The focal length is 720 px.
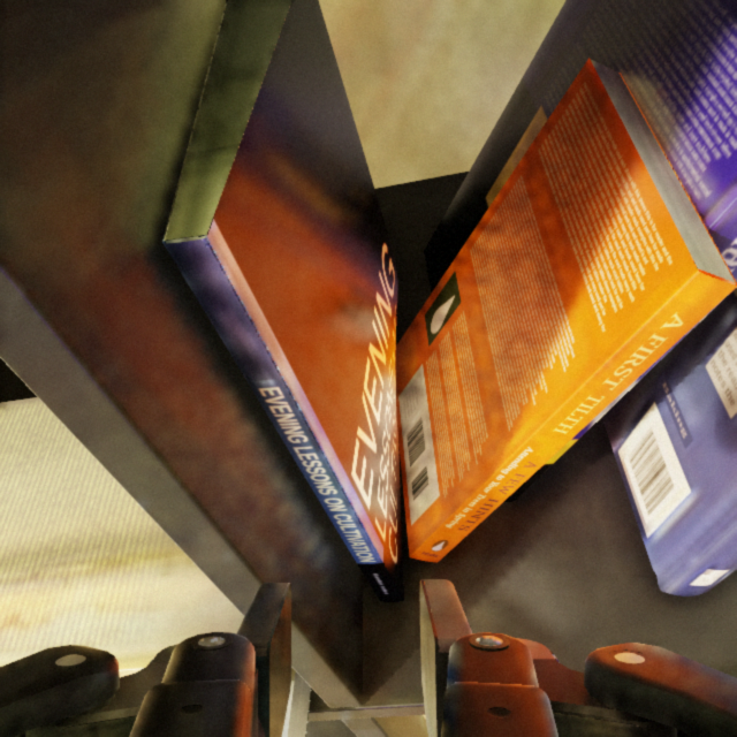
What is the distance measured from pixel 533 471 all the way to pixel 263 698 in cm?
20.8

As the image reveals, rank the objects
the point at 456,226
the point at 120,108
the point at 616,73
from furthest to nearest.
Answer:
1. the point at 456,226
2. the point at 616,73
3. the point at 120,108

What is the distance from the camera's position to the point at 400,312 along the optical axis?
48.1 cm

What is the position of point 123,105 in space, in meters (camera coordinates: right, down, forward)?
(-0.060, -0.065, 0.178)

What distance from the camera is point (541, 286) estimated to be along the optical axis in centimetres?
30.1

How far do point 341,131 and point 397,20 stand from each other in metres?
0.234

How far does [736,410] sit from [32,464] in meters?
0.349

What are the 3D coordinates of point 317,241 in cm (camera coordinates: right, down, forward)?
(-1.9, -4.7, 26.4)

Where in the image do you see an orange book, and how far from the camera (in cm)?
(533,337), 29.7 cm

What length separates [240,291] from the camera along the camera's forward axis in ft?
0.645

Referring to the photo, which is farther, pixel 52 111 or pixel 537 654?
pixel 52 111

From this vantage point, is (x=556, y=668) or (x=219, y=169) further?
(x=219, y=169)

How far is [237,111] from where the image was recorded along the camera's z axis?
218 millimetres

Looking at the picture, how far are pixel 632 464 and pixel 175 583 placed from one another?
223 millimetres

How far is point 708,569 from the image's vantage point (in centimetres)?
30.2

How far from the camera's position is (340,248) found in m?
0.292

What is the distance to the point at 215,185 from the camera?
7.65 inches

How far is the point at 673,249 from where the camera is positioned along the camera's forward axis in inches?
9.14
